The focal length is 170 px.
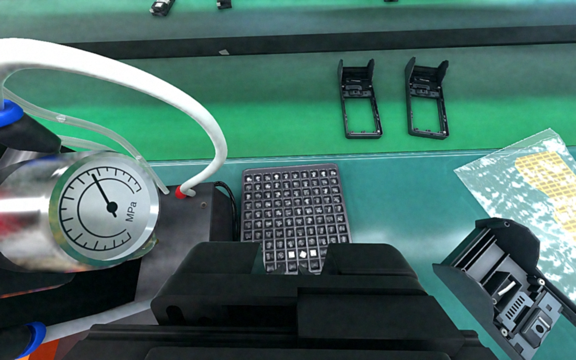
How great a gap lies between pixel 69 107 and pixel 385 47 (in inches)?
29.29

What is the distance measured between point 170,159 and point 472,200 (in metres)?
0.54

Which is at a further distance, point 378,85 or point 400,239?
point 378,85

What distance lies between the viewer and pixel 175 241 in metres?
0.17

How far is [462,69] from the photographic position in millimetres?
405

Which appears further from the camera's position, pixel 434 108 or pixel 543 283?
pixel 434 108

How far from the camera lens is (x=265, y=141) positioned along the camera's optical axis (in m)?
0.34

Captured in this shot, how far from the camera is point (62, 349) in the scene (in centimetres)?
14.2

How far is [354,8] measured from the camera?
1.615 ft

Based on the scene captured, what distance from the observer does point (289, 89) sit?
39.0cm

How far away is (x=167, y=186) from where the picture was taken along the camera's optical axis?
0.625 feet

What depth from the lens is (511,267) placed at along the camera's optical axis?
15.7 centimetres

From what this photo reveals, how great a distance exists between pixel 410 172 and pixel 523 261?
0.17 metres

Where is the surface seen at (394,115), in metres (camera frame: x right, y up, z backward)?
(0.223, 0.134, -0.361)

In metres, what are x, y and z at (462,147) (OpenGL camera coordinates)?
(0.337, 0.063, -0.333)

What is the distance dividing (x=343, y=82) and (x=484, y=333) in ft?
1.55

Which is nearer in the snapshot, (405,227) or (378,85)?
(405,227)

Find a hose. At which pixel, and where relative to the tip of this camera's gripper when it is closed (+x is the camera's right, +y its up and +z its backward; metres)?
(102, 130), offset (-0.130, 0.111, 0.031)
